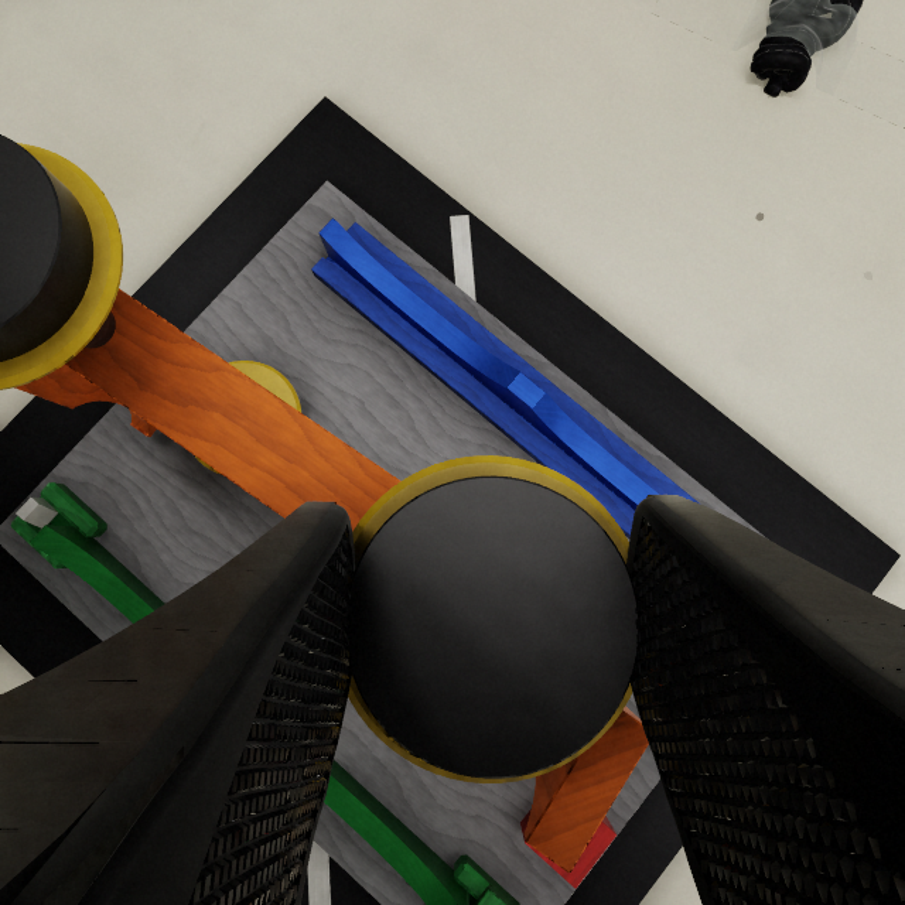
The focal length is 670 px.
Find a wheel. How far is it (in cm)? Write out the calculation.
Pixel: (485, 587)
Endpoints: (492, 455), (492, 783)
Apparent size = 783 - 455 = 328 px
Real size ≈ 4.1 cm
Distance = focal length × real size / apparent size = 670 × 4.1 / 328 = 8.4 cm
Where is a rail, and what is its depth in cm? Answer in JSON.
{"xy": [484, 366], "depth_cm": 24.4}
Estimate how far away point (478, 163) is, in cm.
28.9
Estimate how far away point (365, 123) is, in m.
0.292
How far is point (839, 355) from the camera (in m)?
0.276
